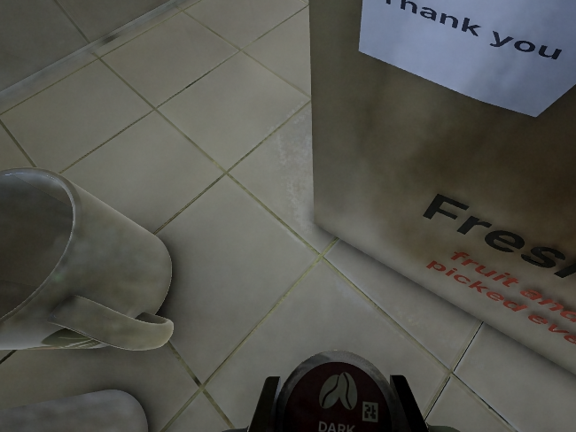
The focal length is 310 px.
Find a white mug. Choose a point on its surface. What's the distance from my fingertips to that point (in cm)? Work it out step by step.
Where the fingertips would meet: pixel (335, 394), depth ≈ 13.6 cm
White mug: pixel (67, 290), depth ≈ 13.9 cm
Forward = object depth − fingertip depth = 13.9 − 13.6 = 0.3 cm
Right of the fingertips ≈ -12.1 cm
Down from the fingertips ≈ -4.5 cm
Straight-line distance = √(forward² + right² + down²) = √(0.3² + (-12.1)² + (-4.5)²) = 12.9 cm
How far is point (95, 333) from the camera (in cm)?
13.7
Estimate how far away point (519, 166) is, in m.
0.102
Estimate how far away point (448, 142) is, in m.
0.108
